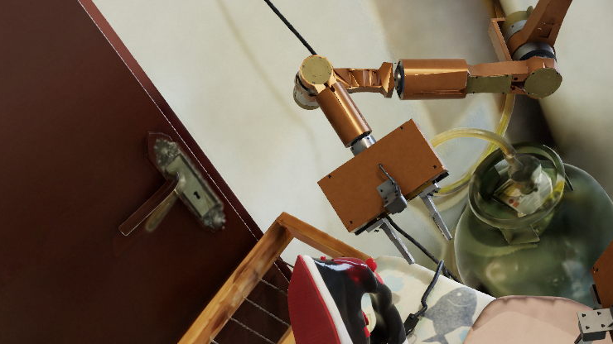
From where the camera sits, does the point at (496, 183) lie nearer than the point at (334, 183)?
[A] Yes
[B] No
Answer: [B] No
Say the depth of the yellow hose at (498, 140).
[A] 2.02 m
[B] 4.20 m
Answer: [A] 2.02 m
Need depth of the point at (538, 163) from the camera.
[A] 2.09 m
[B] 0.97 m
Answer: [A] 2.09 m
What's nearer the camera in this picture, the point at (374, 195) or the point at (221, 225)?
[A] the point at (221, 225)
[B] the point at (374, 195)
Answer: [B] the point at (374, 195)
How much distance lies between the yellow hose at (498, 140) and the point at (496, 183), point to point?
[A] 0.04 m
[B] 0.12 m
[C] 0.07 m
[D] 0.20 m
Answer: [D] 0.20 m
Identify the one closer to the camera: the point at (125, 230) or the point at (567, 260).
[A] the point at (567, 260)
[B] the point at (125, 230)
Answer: [B] the point at (125, 230)
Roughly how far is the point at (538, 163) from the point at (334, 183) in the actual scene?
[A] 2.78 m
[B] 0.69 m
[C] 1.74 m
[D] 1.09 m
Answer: [B] 0.69 m
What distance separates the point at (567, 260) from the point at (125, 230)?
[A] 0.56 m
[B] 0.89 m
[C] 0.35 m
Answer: [B] 0.89 m
